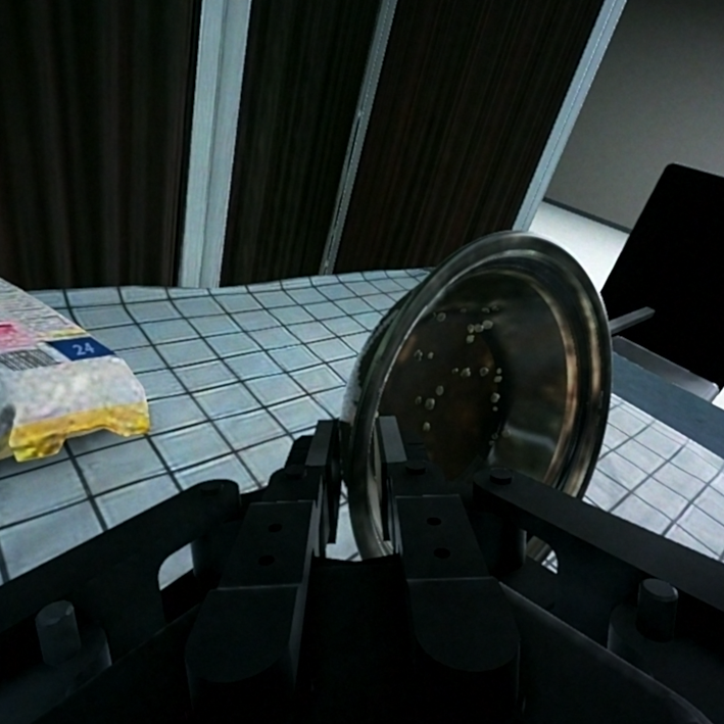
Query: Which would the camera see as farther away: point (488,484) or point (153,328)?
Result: Point (153,328)
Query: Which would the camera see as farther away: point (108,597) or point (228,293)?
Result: Point (228,293)
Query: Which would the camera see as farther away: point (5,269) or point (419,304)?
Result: Point (5,269)
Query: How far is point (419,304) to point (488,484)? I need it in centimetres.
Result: About 5.1 cm
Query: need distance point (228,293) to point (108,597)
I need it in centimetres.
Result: About 50.4 cm
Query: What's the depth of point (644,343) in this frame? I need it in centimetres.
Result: About 145.2 cm
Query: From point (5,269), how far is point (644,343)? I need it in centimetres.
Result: About 152.9 cm
